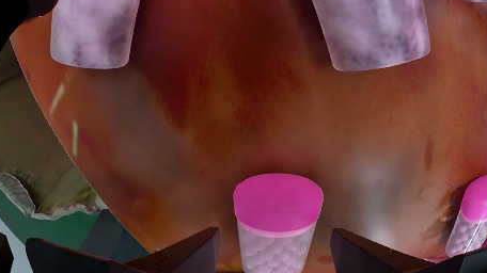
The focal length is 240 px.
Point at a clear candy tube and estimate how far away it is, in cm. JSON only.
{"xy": [269, 242], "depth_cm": 9.8}
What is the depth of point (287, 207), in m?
0.087
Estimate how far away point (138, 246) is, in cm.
24.2
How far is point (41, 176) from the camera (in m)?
0.338
